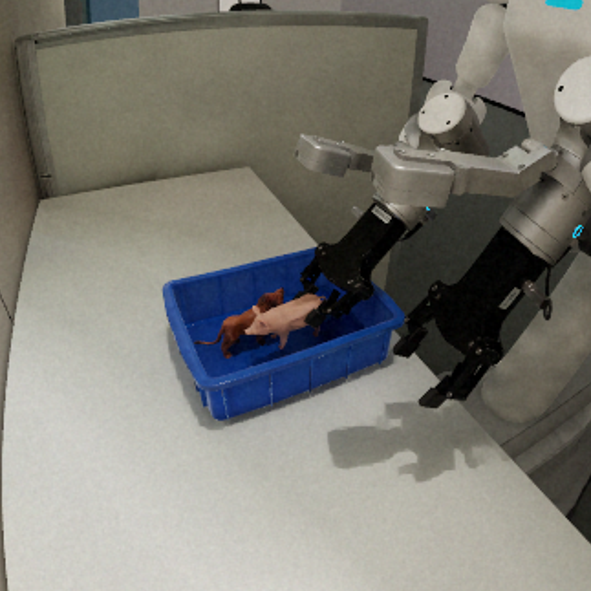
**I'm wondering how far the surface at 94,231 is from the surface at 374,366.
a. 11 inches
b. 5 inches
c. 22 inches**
c

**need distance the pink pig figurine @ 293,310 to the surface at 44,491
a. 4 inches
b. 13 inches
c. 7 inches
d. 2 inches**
b

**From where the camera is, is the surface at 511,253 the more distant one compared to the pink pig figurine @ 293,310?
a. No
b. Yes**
a

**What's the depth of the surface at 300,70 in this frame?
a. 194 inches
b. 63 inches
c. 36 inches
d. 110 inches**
c

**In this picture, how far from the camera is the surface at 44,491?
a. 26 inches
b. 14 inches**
b

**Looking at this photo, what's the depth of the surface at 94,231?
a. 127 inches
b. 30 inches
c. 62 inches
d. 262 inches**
b

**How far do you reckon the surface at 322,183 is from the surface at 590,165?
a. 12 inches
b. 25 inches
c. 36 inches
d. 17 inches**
c

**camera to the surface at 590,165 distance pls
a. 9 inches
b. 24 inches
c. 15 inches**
a

